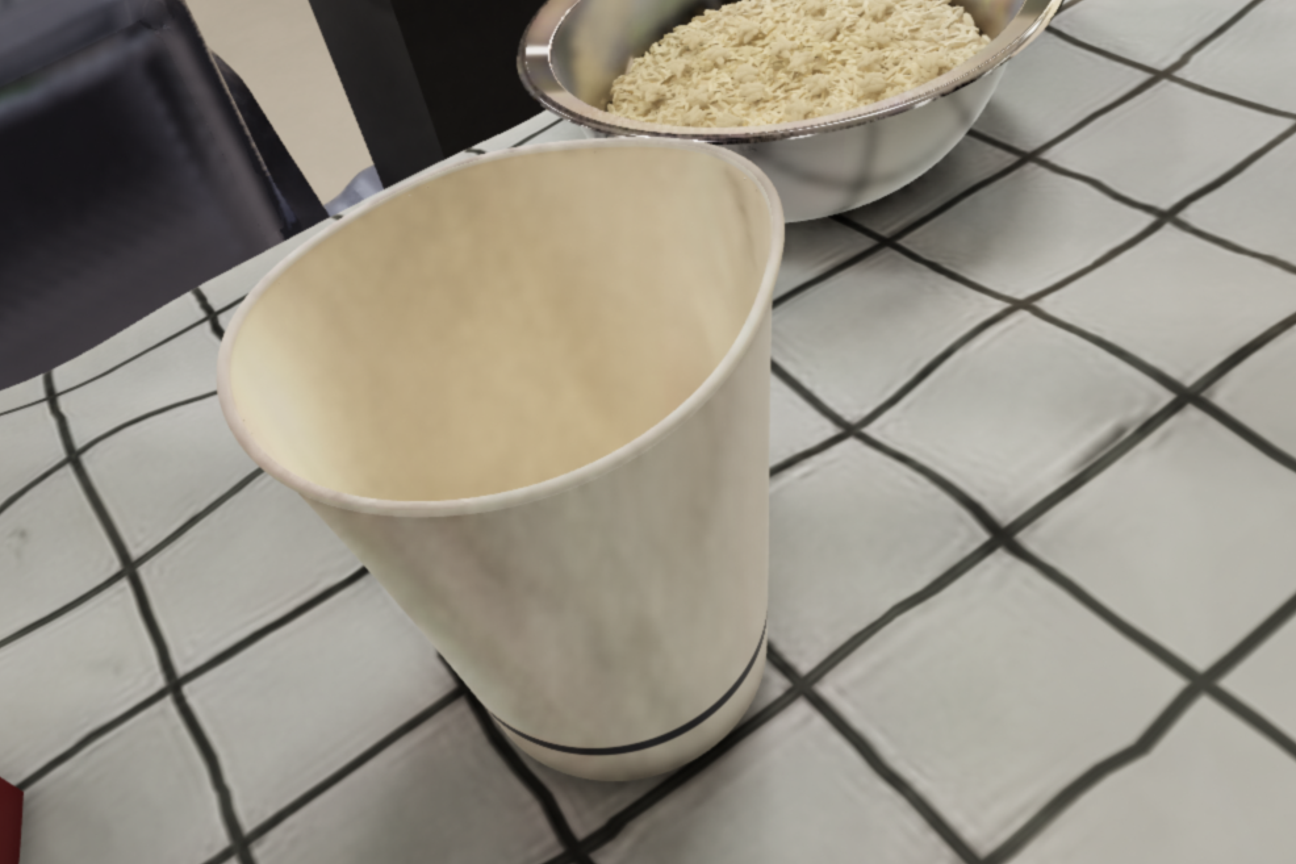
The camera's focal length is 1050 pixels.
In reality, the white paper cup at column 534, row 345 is 6.8 cm wide.
